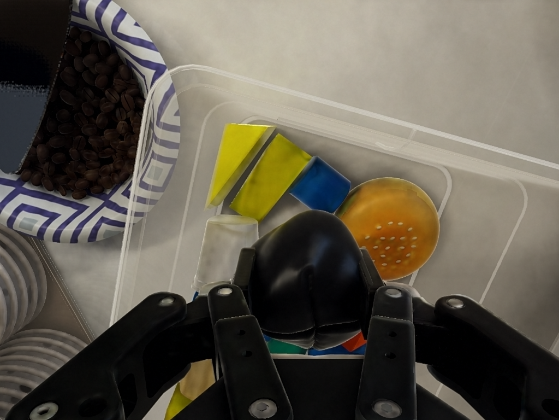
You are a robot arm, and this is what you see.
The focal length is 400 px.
1. Which one's nearer, the spot at (x=473, y=389) or the toy yellow triangle at pixel (x=248, y=142)?
spot at (x=473, y=389)
2. Which one's further back, the yellow toy block at pixel (x=288, y=156) or the spot at (x=480, y=368)?
yellow toy block at pixel (x=288, y=156)
3. Measure how far the spot at (x=480, y=368) and the yellow toy block at pixel (x=288, y=156) are from each other. In centimeters, please.
15.1
